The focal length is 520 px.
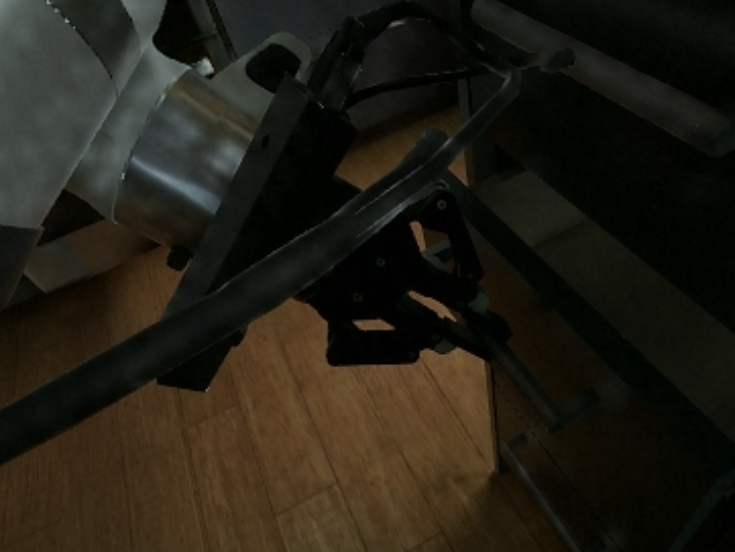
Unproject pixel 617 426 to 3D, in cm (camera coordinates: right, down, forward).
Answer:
(14.1, 8.5, 27.4)

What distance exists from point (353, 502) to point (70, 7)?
951 millimetres

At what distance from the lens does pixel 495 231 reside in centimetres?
34.8

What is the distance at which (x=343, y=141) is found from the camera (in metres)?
0.191

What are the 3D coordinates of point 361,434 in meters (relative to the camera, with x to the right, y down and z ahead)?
(-0.007, 0.338, 1.063)

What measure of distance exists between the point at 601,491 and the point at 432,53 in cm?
156.4

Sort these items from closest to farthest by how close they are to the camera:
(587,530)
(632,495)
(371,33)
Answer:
(371,33) < (632,495) < (587,530)

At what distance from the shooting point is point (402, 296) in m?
0.313

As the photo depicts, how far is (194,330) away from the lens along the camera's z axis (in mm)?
68

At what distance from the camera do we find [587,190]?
0.324 m

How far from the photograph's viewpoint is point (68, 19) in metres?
0.168

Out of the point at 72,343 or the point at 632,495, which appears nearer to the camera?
the point at 632,495

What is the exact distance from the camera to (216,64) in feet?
4.536

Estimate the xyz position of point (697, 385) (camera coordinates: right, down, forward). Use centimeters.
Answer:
(24.6, 8.2, 36.2)

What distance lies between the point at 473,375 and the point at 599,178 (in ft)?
2.769

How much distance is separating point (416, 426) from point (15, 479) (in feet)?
3.024

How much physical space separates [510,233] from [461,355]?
837 millimetres

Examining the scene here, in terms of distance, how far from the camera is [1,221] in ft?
0.547

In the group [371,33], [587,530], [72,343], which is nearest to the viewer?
[371,33]

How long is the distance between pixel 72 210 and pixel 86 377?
156.2 centimetres

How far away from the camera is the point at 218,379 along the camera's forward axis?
126.2cm
